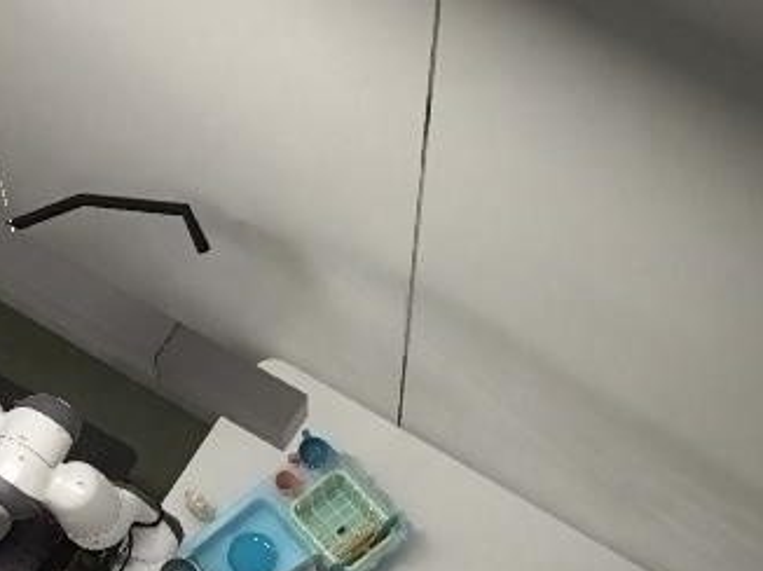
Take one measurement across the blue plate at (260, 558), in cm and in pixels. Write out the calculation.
Real size ~ 9.9 cm
Opposite edges: (227, 555), (278, 555)
Apparent size = 278 - 227 = 51 px
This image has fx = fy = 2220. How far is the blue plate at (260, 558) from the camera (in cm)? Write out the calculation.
Depth = focal length * real size / apparent size = 2220 * 9.9 / 51 = 430.9 cm
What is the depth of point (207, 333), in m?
4.62
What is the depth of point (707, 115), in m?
2.80
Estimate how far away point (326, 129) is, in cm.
346.7
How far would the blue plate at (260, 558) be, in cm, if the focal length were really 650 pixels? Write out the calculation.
Depth = focal length * real size / apparent size = 650 * 9.9 / 51 = 126.2 cm
